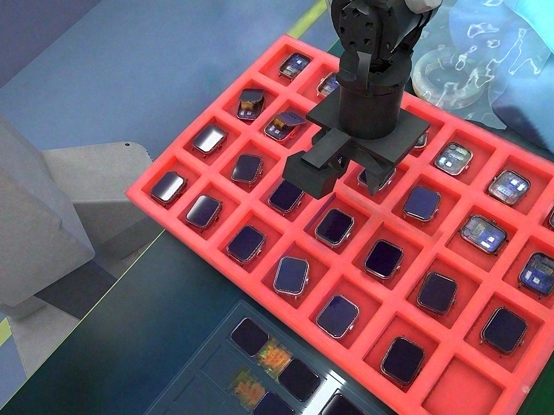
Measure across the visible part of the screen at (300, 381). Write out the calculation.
Physical size ≈ 4.0 cm
Edge pixels: (284, 367), (313, 392)
Size in the image = √((313 - 284)² + (392 - 367)²) = 38 px
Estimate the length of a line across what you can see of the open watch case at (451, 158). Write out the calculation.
Physical size ≈ 3.9 cm
Edge pixels: (440, 152), (469, 168)
Size in the image = √((469 - 440)² + (168 - 152)²) = 33 px
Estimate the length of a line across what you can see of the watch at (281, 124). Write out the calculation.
Physical size ≈ 3.7 cm
Edge pixels: (273, 118), (295, 135)
Size in the image = √((295 - 273)² + (135 - 118)²) = 28 px
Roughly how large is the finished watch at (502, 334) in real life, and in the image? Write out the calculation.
Physical size ≈ 4.5 cm
Edge pixels: (493, 350), (516, 314)
Size in the image = √((516 - 493)² + (350 - 314)²) = 43 px
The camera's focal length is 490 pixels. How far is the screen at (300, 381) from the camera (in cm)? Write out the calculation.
Depth = focal length × physical size / size in the image = 490 × 4.0 / 38 = 51.6 cm
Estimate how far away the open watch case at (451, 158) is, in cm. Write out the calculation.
Depth = focal length × physical size / size in the image = 490 × 3.9 / 33 = 57.9 cm
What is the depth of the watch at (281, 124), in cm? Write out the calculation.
Depth = focal length × physical size / size in the image = 490 × 3.7 / 28 = 64.8 cm
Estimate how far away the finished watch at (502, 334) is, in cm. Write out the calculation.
Depth = focal length × physical size / size in the image = 490 × 4.5 / 43 = 51.3 cm
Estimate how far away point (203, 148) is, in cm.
66.7
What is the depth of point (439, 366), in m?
0.493
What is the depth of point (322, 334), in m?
0.525
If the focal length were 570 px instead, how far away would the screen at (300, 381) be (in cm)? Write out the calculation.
Depth = focal length × physical size / size in the image = 570 × 4.0 / 38 = 60.0 cm
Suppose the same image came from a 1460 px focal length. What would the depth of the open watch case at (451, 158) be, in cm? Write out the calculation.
Depth = focal length × physical size / size in the image = 1460 × 3.9 / 33 = 172.5 cm
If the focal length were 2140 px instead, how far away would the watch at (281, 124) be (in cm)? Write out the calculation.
Depth = focal length × physical size / size in the image = 2140 × 3.7 / 28 = 282.8 cm
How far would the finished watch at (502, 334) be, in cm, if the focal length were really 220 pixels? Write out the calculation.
Depth = focal length × physical size / size in the image = 220 × 4.5 / 43 = 23.0 cm
